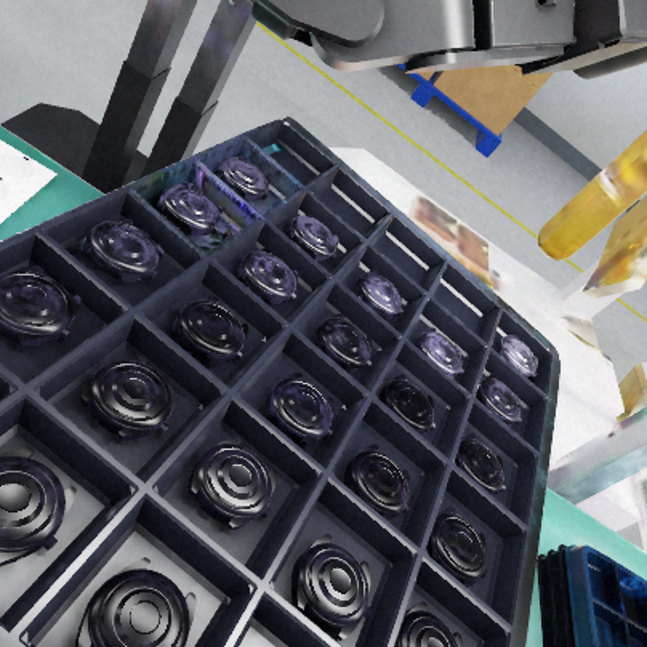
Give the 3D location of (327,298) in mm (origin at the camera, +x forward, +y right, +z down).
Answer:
(420, 3, -17)

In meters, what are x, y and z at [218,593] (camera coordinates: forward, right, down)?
(0.249, -0.044, 0.114)

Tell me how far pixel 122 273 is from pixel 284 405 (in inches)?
4.45

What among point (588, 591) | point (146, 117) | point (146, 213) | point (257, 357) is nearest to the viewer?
point (257, 357)

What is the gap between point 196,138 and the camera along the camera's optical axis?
3.479 feet

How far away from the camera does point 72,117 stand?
137.9 centimetres

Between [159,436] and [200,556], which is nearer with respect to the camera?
[200,556]

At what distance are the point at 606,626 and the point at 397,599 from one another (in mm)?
426

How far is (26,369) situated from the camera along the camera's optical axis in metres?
0.268

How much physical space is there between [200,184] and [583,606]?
52.1 cm

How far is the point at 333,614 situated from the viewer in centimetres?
26.3

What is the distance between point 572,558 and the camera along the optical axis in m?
0.616

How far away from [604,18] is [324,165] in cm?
24.1

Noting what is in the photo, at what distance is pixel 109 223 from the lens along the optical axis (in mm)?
340

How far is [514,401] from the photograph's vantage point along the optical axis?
1.500 ft

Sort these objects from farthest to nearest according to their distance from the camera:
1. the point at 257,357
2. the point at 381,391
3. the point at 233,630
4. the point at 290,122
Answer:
1. the point at 290,122
2. the point at 381,391
3. the point at 257,357
4. the point at 233,630

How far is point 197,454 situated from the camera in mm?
288

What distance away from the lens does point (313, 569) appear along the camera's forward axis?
27.0 cm

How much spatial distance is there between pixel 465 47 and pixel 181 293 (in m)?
0.259

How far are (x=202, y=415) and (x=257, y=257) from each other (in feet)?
0.455

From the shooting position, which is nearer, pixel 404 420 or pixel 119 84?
pixel 404 420

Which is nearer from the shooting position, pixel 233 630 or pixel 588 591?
pixel 233 630

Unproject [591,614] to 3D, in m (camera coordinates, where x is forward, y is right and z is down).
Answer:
(0.561, 0.255, 0.276)
